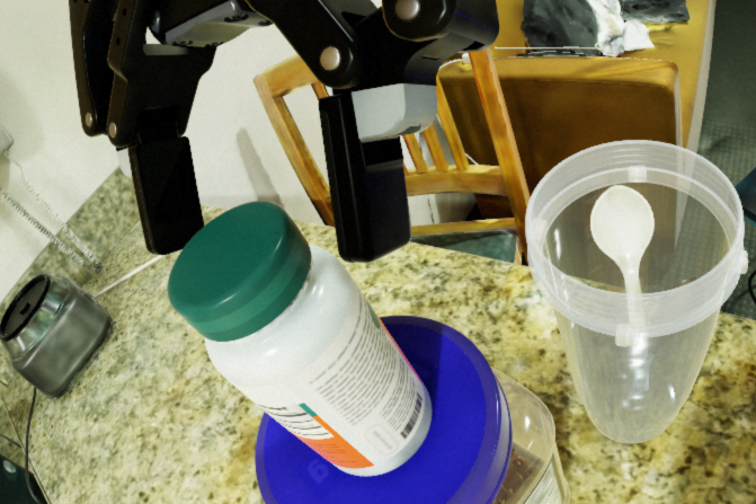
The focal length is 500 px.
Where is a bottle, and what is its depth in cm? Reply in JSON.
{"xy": [338, 376], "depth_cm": 14.0}
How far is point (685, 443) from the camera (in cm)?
28.7
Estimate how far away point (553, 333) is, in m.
0.39
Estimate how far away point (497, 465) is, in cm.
17.8
